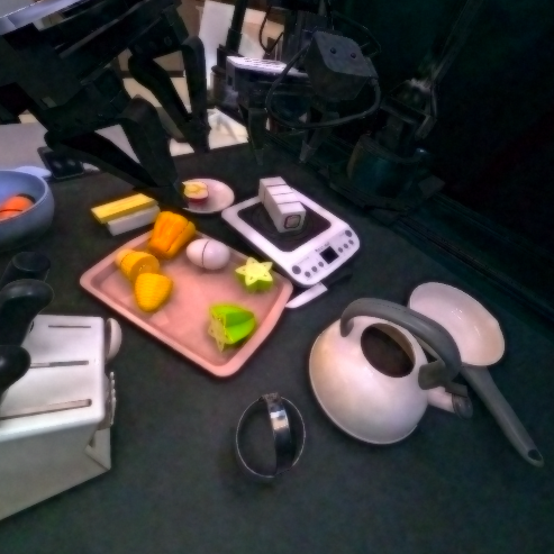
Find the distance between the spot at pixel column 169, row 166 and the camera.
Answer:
16.0 centimeters
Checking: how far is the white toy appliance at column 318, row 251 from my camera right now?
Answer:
38.4 centimeters
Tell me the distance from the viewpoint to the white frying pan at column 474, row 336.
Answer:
35.5 centimeters
